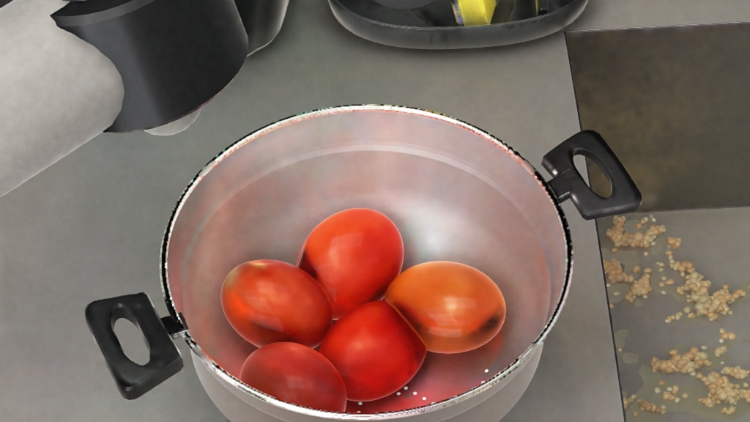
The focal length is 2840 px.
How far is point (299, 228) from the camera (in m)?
1.786
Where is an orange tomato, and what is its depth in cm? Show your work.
Pixel: (450, 303)
Edges: (417, 264), (484, 344)
Span in the image = √((484 - 417)² + (344 - 264)²) = 104 px
Real span ≈ 6.7 cm
Distance = focal length · real span / span in the image = 2840 · 6.7 / 104 = 183.0 cm
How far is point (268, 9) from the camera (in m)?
1.930
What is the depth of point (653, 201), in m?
2.119
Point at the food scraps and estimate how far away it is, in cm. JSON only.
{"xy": [696, 285], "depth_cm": 207.8}
